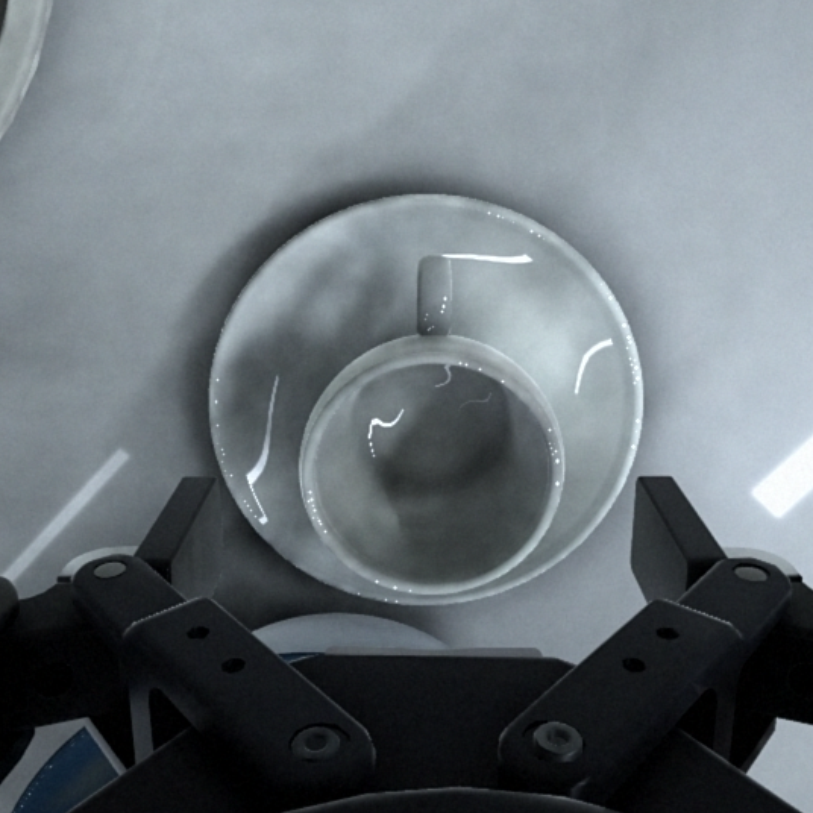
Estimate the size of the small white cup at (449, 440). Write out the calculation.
Physical size: about 6.5 cm
Edge pixels: (355, 573), (509, 358)
Size in pixels = sqrt((509 - 355)^2 + (573 - 358)^2) = 264 px
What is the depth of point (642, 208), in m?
0.253
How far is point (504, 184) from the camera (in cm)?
25.1
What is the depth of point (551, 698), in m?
0.102
